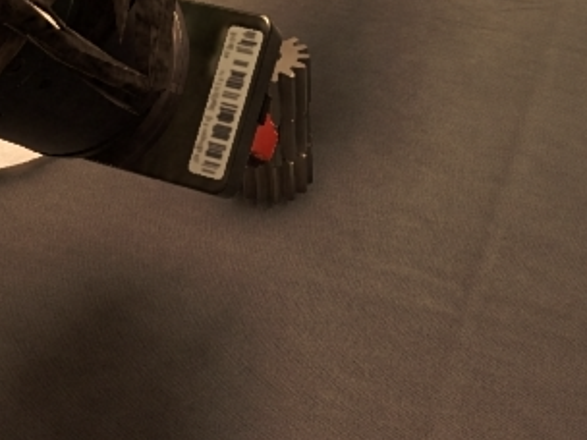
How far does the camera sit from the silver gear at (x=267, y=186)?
40.4 centimeters.
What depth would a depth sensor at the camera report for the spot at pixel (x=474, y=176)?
41.7 centimeters.
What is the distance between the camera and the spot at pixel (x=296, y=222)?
39.7 centimeters.
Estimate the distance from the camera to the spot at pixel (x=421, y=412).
31.9 centimeters.
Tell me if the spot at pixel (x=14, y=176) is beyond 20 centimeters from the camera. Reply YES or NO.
YES.
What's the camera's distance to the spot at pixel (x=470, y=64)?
49.1 centimeters.
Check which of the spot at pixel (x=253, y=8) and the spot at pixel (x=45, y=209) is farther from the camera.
The spot at pixel (x=253, y=8).
